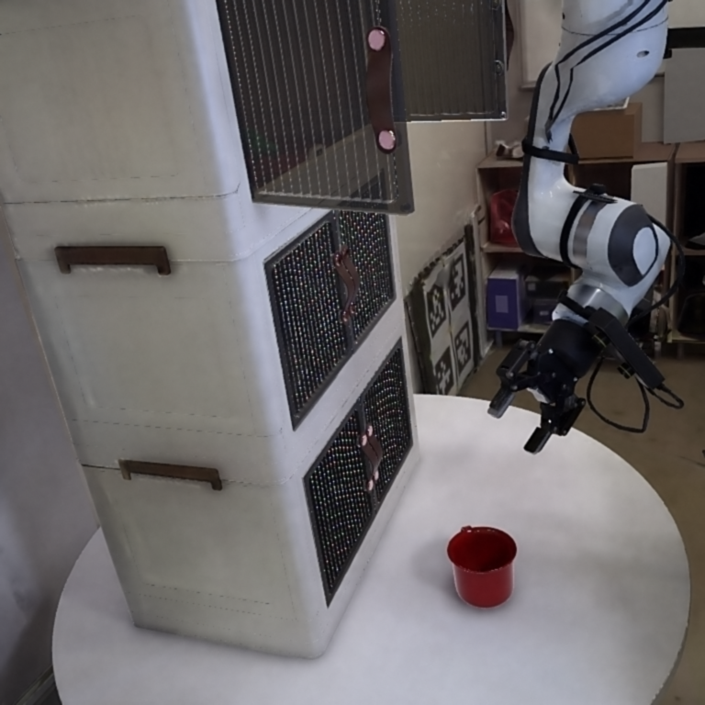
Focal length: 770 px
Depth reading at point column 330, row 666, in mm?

965 millimetres

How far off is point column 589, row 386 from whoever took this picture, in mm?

1047 millimetres

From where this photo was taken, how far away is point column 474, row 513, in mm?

1200 millimetres

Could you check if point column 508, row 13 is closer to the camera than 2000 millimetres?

yes

